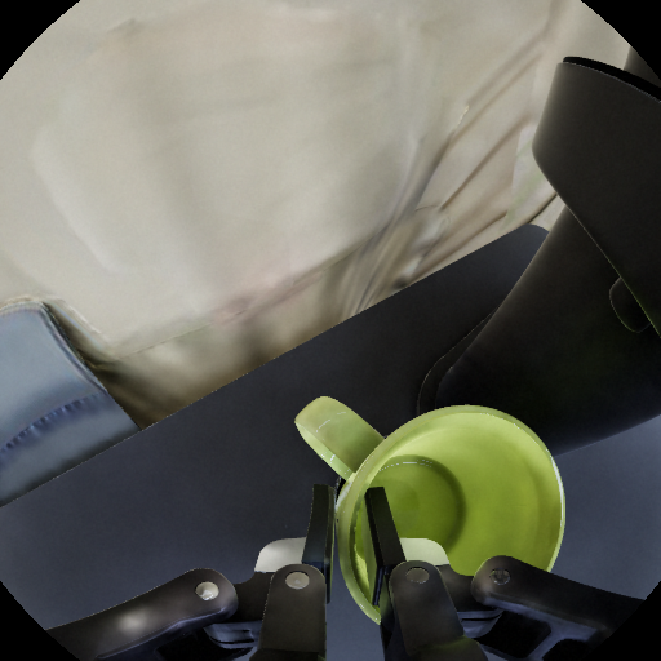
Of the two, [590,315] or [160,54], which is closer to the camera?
[590,315]

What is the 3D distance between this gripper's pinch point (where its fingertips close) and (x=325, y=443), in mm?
27

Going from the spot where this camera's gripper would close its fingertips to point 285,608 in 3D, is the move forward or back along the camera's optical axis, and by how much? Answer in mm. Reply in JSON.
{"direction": "back", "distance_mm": 53}

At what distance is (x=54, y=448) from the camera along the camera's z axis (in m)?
0.288

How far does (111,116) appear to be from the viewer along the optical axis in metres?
0.119

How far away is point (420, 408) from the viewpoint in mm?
210

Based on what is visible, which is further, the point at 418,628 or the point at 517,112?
the point at 517,112

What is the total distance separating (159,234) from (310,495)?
24.8cm

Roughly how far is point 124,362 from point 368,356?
0.354 m

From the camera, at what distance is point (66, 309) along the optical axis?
0.242 m

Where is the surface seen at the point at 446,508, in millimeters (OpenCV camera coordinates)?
(70, 108, 140)

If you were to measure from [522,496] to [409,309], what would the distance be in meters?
0.208

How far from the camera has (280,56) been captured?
13.2cm

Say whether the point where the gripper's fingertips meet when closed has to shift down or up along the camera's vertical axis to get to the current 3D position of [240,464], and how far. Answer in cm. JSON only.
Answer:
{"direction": "down", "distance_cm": 3.9}

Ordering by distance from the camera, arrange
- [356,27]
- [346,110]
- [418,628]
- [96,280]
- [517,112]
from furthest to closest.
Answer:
[517,112] → [96,280] → [346,110] → [356,27] → [418,628]

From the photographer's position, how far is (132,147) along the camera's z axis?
0.476ft

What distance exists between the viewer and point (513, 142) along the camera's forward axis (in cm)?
39.3

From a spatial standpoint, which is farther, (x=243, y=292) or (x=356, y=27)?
(x=243, y=292)

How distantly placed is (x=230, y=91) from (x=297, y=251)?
0.179 metres

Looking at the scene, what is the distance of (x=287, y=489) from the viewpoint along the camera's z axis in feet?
0.614

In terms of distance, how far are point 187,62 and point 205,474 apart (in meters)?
0.300

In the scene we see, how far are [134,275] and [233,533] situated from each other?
24.9 centimetres

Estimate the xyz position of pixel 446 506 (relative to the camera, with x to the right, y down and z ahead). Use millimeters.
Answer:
(70, 107, 140)

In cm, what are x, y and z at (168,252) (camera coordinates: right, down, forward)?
(-15.0, -7.2, 22.8)

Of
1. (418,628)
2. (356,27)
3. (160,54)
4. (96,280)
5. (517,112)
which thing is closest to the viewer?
(418,628)

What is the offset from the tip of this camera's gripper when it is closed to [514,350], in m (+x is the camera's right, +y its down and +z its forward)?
(0.076, -0.056, 0.021)

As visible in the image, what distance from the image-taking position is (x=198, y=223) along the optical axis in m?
0.217
